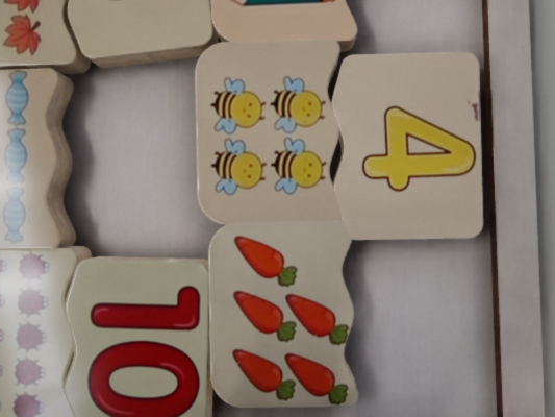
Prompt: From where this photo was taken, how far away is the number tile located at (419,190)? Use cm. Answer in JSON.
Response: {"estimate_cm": 8.3}

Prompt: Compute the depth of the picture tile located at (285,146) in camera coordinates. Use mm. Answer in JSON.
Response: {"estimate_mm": 85}

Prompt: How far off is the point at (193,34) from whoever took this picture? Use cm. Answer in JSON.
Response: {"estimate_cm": 8.6}

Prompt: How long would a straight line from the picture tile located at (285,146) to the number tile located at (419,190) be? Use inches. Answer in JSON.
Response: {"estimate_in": 1.0}

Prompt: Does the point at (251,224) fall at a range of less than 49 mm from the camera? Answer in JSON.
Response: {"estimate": false}

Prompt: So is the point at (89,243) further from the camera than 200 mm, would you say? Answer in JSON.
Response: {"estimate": false}

